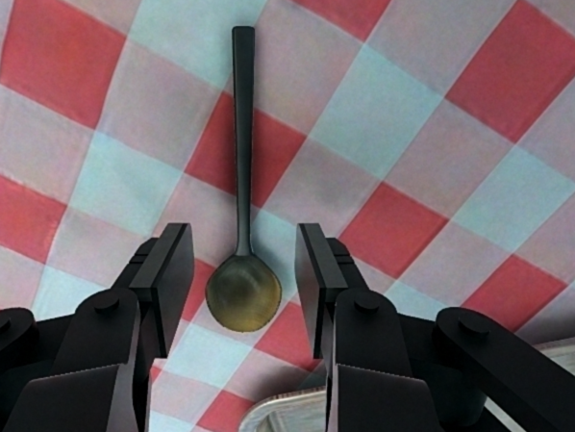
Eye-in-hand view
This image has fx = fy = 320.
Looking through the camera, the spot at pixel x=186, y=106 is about 12.6 cm away.
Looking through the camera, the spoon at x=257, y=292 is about 16.3 cm away.
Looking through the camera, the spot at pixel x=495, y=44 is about 12.9 cm away.
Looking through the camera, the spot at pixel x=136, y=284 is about 7.1 cm away.
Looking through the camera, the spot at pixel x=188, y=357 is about 18.6 cm away.
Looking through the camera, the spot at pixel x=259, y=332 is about 18.3 cm away.
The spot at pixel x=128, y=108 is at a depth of 12.3 cm.
